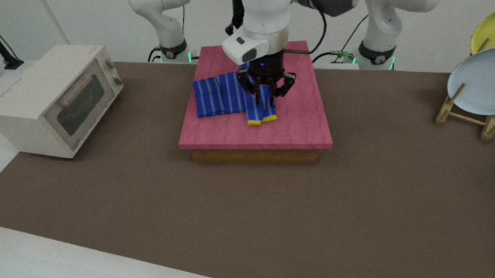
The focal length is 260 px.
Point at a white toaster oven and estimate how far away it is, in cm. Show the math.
Location: (67, 89)
Endpoints: (15, 146), (108, 53)
Size in the image = √((108 − 15)² + (146 − 53)²) = 132 px
True size ≈ 41.6 cm
Depth = focal length × true size / size in the image = 260 × 41.6 / 132 = 81.9 cm
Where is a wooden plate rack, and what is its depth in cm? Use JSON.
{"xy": [488, 133], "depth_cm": 69.4}
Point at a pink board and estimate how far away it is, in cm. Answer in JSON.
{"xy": [231, 139], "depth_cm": 67.3}
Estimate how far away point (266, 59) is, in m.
0.530
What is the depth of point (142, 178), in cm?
75.8
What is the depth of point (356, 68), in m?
0.977
